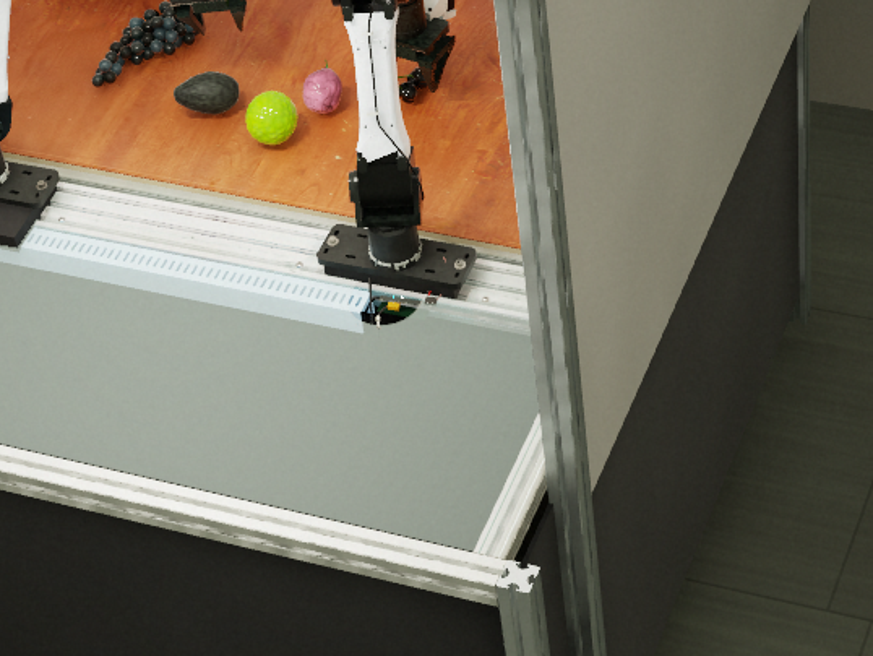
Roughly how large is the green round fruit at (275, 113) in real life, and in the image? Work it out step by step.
True span ≈ 7.1 cm
Endpoints: (253, 136), (290, 99)
Span in the image = sqrt((290 - 253)^2 + (136 - 99)^2) = 52 px
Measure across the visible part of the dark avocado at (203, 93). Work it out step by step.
True span ≈ 9.1 cm
Endpoints: (174, 93), (239, 93)
Span in the image = 239 - 174 = 65 px
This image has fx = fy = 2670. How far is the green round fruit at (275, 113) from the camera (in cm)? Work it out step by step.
Distance = focal length * true span / span in the image = 2670 * 7.1 / 52 = 364.6 cm
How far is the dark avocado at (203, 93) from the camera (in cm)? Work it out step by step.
Distance = focal length * true span / span in the image = 2670 * 9.1 / 65 = 373.8 cm
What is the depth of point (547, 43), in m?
2.702
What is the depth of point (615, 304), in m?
3.149
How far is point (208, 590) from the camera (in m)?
3.355
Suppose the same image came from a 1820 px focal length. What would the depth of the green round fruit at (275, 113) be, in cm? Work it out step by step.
Distance = focal length * true span / span in the image = 1820 * 7.1 / 52 = 248.5 cm
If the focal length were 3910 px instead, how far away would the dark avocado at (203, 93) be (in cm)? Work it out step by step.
Distance = focal length * true span / span in the image = 3910 * 9.1 / 65 = 547.4 cm
